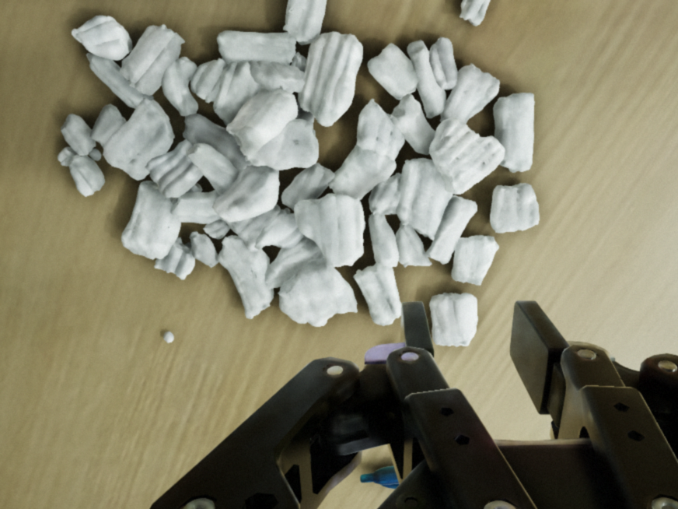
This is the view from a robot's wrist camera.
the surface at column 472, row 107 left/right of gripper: right
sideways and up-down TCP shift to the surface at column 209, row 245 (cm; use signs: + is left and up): [+11, +1]
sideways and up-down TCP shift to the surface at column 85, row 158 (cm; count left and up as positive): [+16, +5]
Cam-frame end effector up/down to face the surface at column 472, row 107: up
